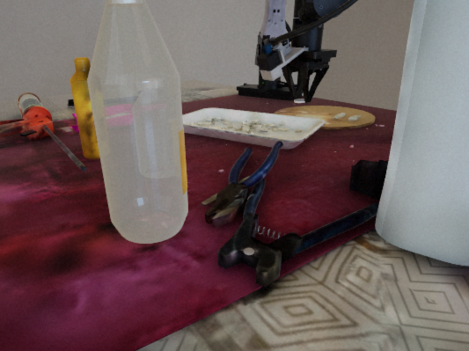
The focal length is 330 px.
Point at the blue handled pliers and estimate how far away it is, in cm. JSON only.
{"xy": [222, 207], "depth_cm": 33.6}
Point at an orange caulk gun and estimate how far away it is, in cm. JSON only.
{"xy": [41, 127], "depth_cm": 63.3}
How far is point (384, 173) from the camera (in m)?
0.325
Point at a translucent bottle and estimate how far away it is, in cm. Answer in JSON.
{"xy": [139, 78], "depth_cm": 23.9}
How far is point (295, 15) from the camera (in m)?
0.617
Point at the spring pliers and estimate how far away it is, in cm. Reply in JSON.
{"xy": [251, 250], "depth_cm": 26.2}
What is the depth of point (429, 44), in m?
0.219
